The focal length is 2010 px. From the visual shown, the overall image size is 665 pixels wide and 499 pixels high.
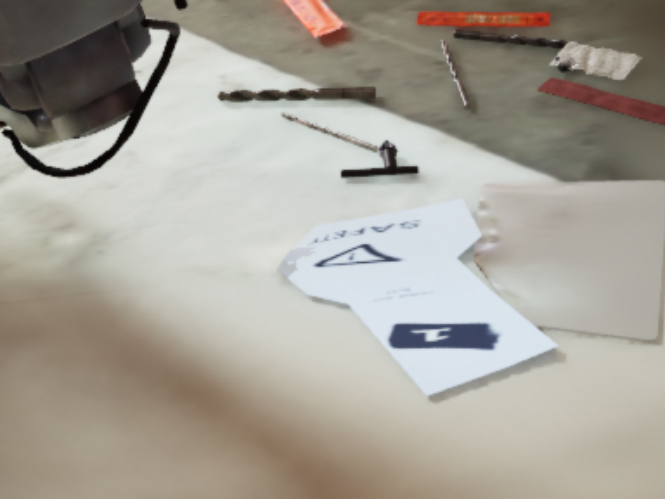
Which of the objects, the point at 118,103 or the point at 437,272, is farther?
the point at 437,272

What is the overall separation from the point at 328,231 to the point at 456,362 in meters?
0.174

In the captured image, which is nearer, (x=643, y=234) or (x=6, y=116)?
(x=6, y=116)

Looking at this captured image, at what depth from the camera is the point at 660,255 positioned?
4.323 feet

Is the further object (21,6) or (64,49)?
(64,49)

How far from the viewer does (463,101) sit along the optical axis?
1.498 meters

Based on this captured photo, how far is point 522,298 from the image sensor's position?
4.217 feet

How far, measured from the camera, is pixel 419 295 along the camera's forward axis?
1.293 metres

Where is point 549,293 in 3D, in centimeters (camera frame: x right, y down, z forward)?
(14.0, 2.8, 128.9)

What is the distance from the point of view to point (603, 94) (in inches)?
59.10

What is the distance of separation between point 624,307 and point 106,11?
392 mm

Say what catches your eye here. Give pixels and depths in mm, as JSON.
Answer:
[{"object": "small plastic bag", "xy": [601, 59], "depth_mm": 1531}, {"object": "greyish beige sheet", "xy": [603, 281], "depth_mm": 1297}, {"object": "black chuck key", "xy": [388, 156], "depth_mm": 1425}, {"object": "white paper leaflet", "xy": [425, 331], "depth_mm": 1260}, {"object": "dark red strip", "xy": [594, 96], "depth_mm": 1497}, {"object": "orange drill bit packet", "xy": [535, 16], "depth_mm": 1611}]

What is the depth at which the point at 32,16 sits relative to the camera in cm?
105.3

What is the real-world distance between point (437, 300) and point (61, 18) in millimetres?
339

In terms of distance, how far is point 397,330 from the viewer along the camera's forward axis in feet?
4.145

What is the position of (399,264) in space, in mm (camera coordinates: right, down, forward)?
(44, 10, 1325)

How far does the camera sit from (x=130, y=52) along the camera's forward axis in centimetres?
119.9

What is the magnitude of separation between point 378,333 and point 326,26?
16.30 inches
